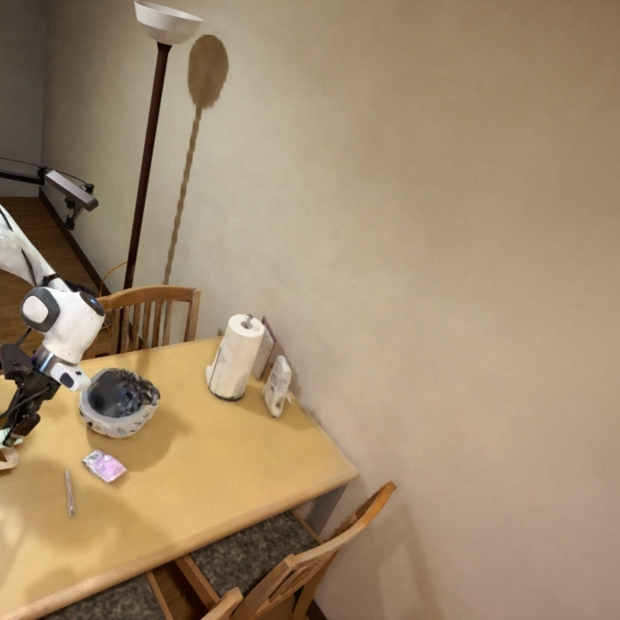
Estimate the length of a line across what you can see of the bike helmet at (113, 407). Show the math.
Actual size ~ 21.0 cm
Edges: (97, 432), (136, 374)
Apparent size = sqrt((136 - 97)**2 + (432 - 374)**2) = 70 px
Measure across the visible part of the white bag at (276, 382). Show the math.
Actual size ~ 20.3 cm
Edges: (276, 359), (276, 417)
Apparent size = 417 - 359 = 58 px
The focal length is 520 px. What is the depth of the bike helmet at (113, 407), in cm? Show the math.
Depth = focal length * actual size / apparent size = 520 * 21.0 / 70 = 156.0 cm
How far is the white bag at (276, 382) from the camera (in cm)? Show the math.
Depth = focal length * actual size / apparent size = 520 * 20.3 / 58 = 182.0 cm
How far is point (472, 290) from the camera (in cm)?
131.8
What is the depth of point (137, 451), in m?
1.541
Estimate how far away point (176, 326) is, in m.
2.660
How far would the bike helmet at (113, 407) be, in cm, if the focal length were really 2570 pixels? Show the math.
Depth = focal length * actual size / apparent size = 2570 * 21.0 / 70 = 771.0 cm
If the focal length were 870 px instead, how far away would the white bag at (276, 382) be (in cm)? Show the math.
Depth = focal length * actual size / apparent size = 870 * 20.3 / 58 = 304.5 cm
